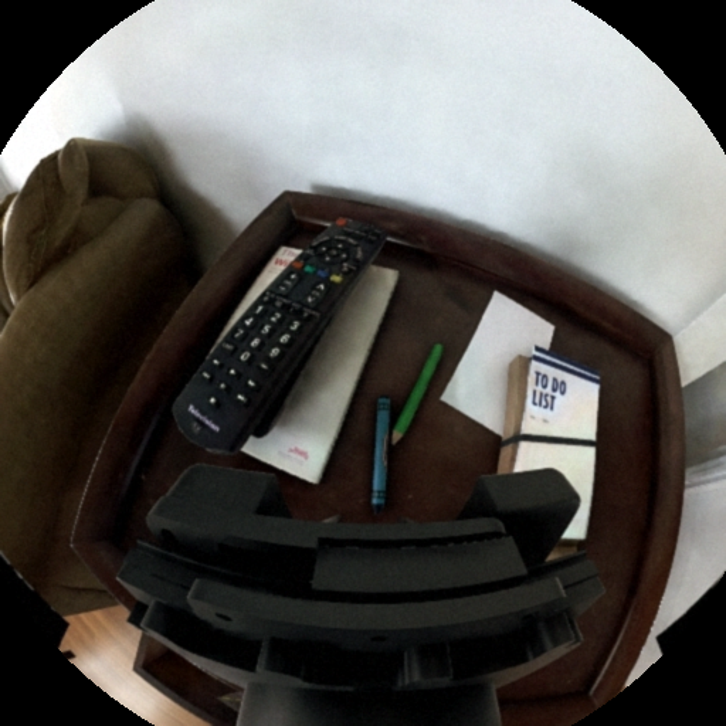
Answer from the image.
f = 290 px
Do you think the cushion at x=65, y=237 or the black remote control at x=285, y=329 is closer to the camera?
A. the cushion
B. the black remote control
B. the black remote control
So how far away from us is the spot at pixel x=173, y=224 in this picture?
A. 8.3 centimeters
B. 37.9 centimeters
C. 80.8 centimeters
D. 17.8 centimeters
B. 37.9 centimeters
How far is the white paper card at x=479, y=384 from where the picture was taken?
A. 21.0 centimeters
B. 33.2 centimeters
A. 21.0 centimeters
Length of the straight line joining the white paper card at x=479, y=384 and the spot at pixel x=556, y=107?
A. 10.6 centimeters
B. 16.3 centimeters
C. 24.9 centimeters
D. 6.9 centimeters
C. 24.9 centimeters
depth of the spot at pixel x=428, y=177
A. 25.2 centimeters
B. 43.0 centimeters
A. 25.2 centimeters
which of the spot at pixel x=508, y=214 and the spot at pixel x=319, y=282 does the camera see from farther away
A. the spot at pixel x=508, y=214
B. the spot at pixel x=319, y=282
A. the spot at pixel x=508, y=214
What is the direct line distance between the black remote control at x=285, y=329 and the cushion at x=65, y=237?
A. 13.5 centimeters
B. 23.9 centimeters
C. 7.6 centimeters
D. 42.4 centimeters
D. 42.4 centimeters
